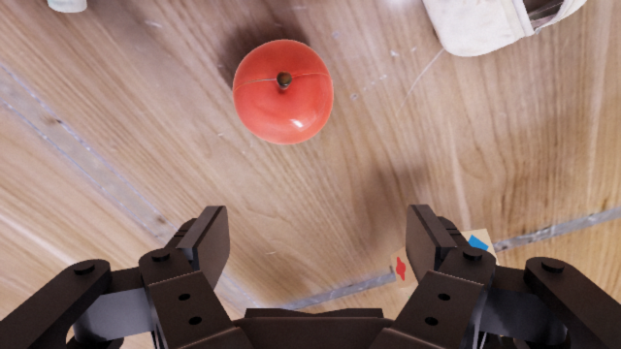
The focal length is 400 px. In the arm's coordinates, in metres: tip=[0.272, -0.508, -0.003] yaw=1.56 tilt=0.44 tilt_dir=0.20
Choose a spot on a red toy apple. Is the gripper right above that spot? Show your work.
Red toy apple: pixel (297, 107)
Spot straight below the gripper: (303, 123)
Error right in the picture ~ -0.003 m
Error up in the picture ~ 0.008 m
Picture right, in the arm's axes = (cos(yaw), sin(yaw)) = (cos(1.56), sin(1.56)) = (0.011, 1.000)
Picture up, in the arm's axes = (-sin(yaw), cos(yaw)) = (-1.000, 0.011)
Move = error right * picture right + error up * picture up = -0.003 * (0.011, 1.000) + 0.008 * (-1.000, 0.011) = (-0.008, -0.003) m
New position = tip + move = (0.272, -0.508) + (-0.008, -0.003) = (0.264, -0.511) m
Distance to move = sqrt((-0.008)**2 + (-0.003)**2) = 0.009 m
Lined up (within 0.02 m)? 0.009 < 0.02, so yes
